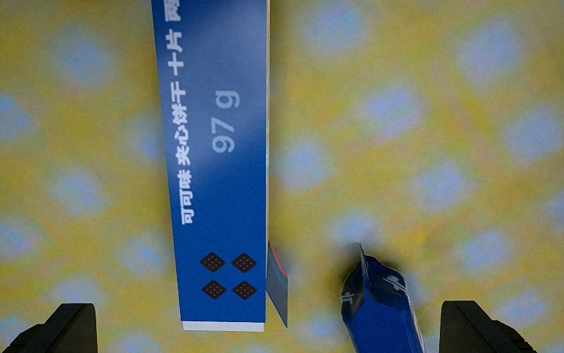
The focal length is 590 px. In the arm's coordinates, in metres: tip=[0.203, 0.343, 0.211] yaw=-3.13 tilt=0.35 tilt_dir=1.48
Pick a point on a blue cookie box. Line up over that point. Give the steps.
Blue cookie box: at (233, 142)
Going straight down, the gripper lands at: (279, 85)
Gap right in the picture ≈ -0.020 m
Gap up in the picture ≈ -0.009 m
Picture right, in the arm's axes = (cos(yaw), sin(yaw)) = (cos(-3.13), sin(-3.13)) = (-1.000, -0.012)
Picture up, in the arm's axes = (-sin(yaw), cos(yaw)) = (0.012, -1.000)
Move = gap right × picture right + gap up × picture up = -0.020 × (-1.000, -0.012) + (-0.009) × (0.012, -1.000) = (0.020, 0.009) m
New position = tip + move = (0.203, 0.343) + (0.020, 0.009) = (0.223, 0.352) m
Distance to move = √(0.020² + 0.009²) = 0.022 m
Lined up already (within 0.02 m)? 0.022 ≥ 0.02, so no
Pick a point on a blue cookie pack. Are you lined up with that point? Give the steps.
Blue cookie pack: at (366, 299)
Going straight down, the gripper lands at: (279, 85)
Gap right in the picture ≈ 0.050 m
Gap up in the picture ≈ -0.108 m
Picture right, in the arm's axes = (cos(yaw), sin(yaw)) = (cos(-3.13), sin(-3.13)) = (-1.000, -0.012)
Picture up, in the arm's axes = (-sin(yaw), cos(yaw)) = (0.012, -1.000)
Move = gap right × picture right + gap up × picture up = 0.050 × (-1.000, -0.012) + (-0.108) × (0.012, -1.000) = (-0.051, 0.107) m
New position = tip + move = (0.203, 0.343) + (-0.051, 0.107) = (0.152, 0.450) m
Distance to move = √((-0.051)² + 0.107²) = 0.119 m
Lined up (within 0.02 m)? 0.119 ≥ 0.02, so no
